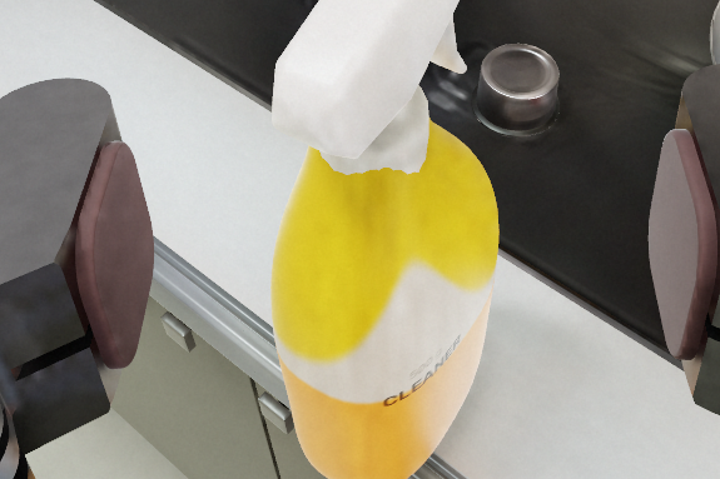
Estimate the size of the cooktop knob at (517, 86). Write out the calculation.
True size ≈ 4.7 cm
Edge pixels: (511, 130), (524, 43)
Size in pixels = sqrt((524 - 511)^2 + (130 - 43)^2) = 88 px
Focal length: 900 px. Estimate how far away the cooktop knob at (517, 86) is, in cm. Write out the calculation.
Distance = focal length * true size / size in pixels = 900 * 4.7 / 88 = 48.1 cm
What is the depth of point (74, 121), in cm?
14.5
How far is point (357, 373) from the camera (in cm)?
27.0
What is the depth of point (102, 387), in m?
0.136
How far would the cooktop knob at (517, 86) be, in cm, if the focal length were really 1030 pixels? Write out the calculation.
Distance = focal length * true size / size in pixels = 1030 * 4.7 / 88 = 55.0 cm
